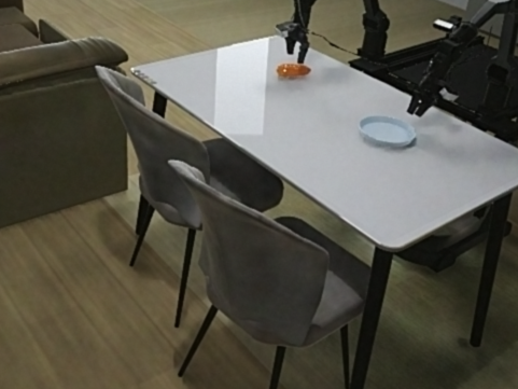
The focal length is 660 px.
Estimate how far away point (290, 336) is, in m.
1.728
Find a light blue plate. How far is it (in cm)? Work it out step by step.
Location: (379, 124)
Opposite edges: (359, 128), (415, 134)
Size in pixels = √((415 − 359)² + (134 − 128)²) = 56 px
Actual size ≈ 17.4 cm
Distance = focal length × actual size ÷ size in pixels = 660 × 17.4 ÷ 56 = 205.1 cm
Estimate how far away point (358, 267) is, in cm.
195.5
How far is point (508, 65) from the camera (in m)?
2.207
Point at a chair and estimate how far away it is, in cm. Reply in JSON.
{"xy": [307, 290], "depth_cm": 163.3}
